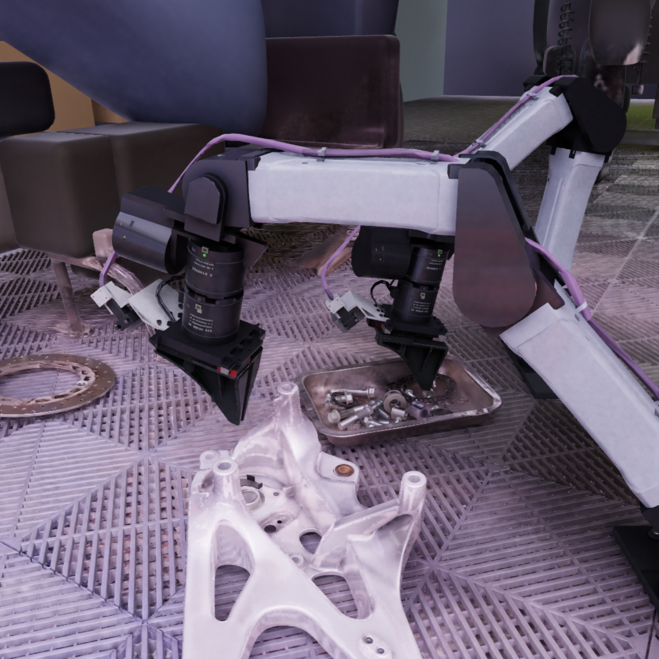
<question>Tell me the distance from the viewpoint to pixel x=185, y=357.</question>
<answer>Approx. 0.671m.</answer>
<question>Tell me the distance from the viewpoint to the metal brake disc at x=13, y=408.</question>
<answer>Approx. 0.932m.</answer>
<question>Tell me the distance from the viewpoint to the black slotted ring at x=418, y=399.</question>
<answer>Approx. 0.947m.</answer>
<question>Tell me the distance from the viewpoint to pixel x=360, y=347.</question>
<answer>Approx. 1.154m.</answer>
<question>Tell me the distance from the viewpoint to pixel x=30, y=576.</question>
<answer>Approx. 0.661m.</answer>
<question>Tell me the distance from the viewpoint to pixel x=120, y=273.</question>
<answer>Approx. 1.023m.</answer>
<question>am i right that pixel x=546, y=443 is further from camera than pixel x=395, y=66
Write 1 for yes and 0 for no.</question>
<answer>0</answer>
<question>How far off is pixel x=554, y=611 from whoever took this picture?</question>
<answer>Approx. 0.609m.</answer>
